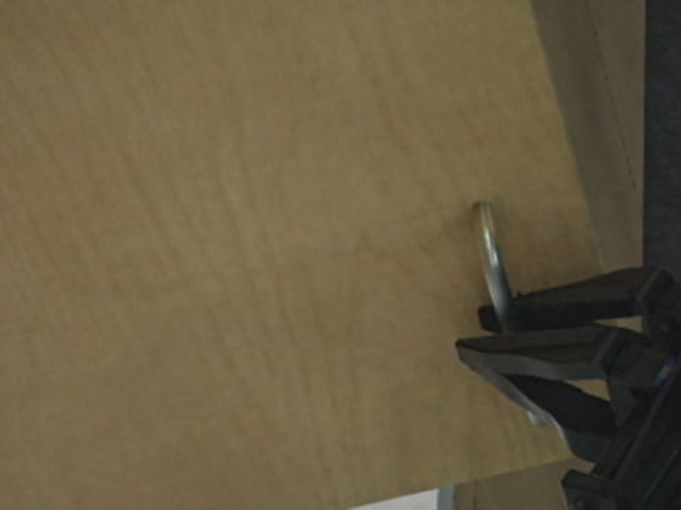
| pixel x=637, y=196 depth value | 9.7 feet |
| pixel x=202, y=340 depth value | 4.2 feet |
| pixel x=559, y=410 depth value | 4.0 feet |
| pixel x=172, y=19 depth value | 3.8 feet |
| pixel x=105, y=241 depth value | 4.1 feet |
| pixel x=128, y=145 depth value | 4.0 feet |
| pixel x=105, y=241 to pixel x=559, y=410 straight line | 0.6 feet |
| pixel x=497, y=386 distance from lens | 4.1 feet |
